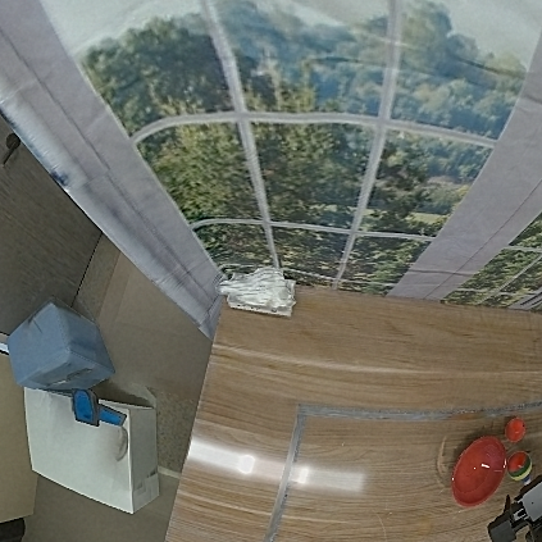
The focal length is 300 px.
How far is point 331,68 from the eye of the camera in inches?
7.78

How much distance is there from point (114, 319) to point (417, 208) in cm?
167.1

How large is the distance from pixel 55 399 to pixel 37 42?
1478 mm

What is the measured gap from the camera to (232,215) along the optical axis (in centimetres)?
43.2

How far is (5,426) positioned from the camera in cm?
93.0

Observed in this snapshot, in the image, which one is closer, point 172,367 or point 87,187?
point 87,187

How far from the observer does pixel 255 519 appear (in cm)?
46.8

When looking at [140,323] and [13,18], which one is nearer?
[13,18]

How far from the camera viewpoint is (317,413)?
567mm

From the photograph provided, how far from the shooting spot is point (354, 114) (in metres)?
0.238

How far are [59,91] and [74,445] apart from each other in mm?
1417

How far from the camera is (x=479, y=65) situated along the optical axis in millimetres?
160

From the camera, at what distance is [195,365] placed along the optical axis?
1445 millimetres

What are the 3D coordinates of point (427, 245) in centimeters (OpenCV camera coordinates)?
(25.1, -3.9, 42.9)

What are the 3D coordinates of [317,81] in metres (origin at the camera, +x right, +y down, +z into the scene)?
(0.044, -0.156, 0.211)

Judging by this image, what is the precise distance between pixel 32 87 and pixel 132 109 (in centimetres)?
10.2

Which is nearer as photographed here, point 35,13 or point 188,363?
point 35,13
